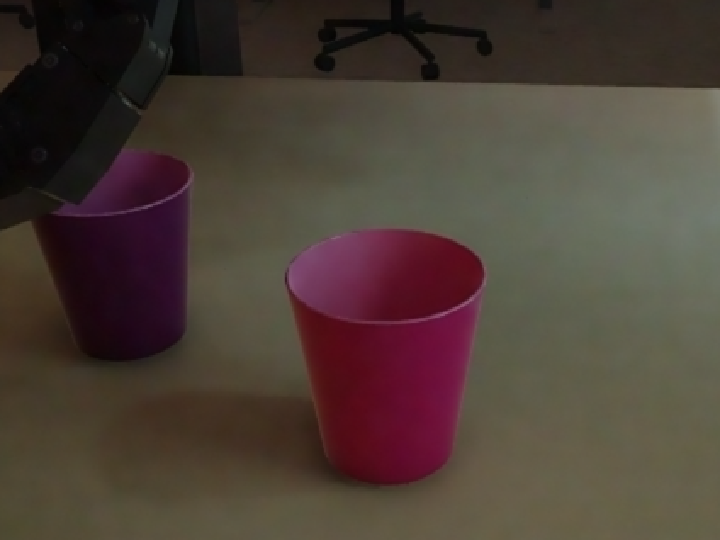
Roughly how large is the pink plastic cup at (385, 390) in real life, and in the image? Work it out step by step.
Real size ≈ 10.4 cm
Edge pixels: (385, 229), (385, 485)
Apparent size = 485 - 229 = 256 px
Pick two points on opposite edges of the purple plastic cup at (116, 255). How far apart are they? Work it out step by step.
Real size ≈ 6.5 cm
Edge pixels: (42, 253), (188, 258)
Apparent size = √((188 - 42)² + (258 - 253)²) = 146 px
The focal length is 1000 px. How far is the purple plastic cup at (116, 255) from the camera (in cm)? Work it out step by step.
Depth = focal length · real size / apparent size = 1000 · 6.5 / 146 = 44.5 cm
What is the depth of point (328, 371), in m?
0.372
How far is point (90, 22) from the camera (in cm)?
29.0
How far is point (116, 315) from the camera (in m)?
0.461
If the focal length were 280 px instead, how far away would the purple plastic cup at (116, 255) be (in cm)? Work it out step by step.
Depth = focal length · real size / apparent size = 280 · 6.5 / 146 = 12.5 cm
